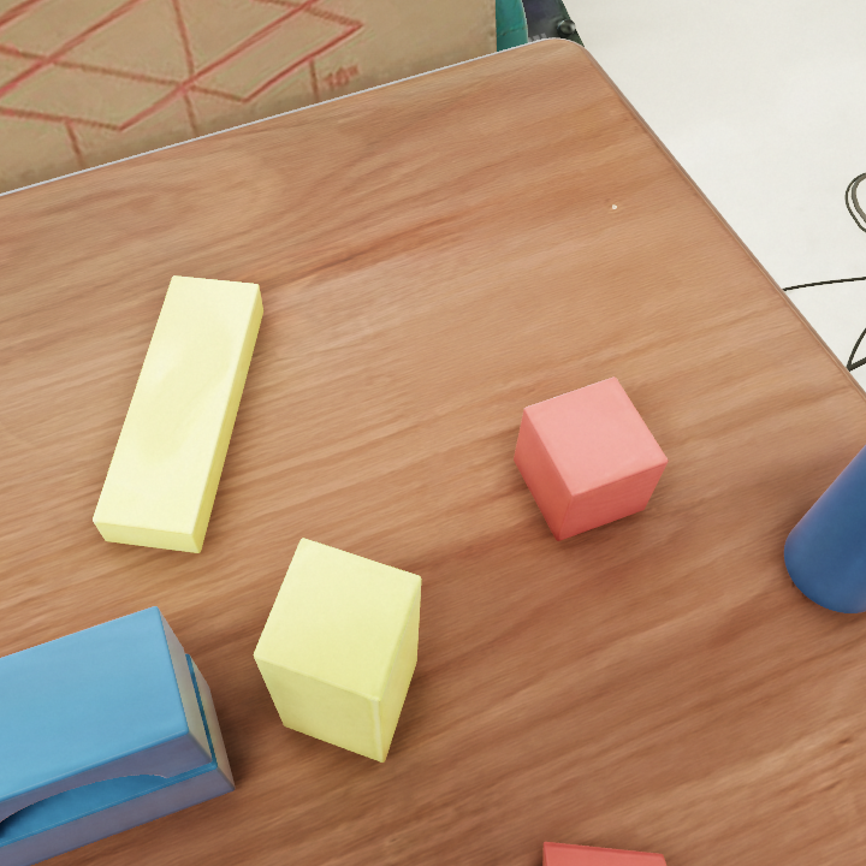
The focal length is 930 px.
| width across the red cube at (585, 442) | 40 millimeters |
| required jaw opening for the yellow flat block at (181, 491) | 31 millimeters |
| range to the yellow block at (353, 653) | 192 millimeters |
